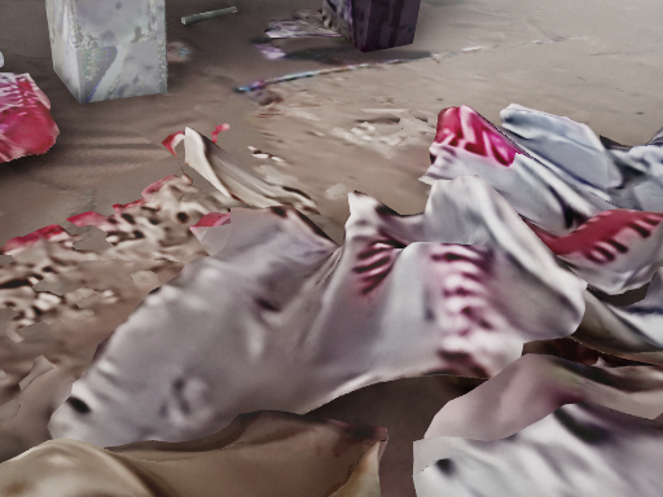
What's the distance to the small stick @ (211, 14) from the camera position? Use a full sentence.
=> The distance between the camera and the small stick @ (211, 14) comes out to 51.3cm.
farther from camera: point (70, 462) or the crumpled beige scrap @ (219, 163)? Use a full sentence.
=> Comparing point (70, 462) with the crumpled beige scrap @ (219, 163), the object at greater depth is the crumpled beige scrap @ (219, 163).
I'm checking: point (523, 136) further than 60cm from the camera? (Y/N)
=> N.
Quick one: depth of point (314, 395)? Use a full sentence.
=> The camera sees point (314, 395) at a depth of 21.4cm.
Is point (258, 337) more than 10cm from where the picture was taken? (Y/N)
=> Y.
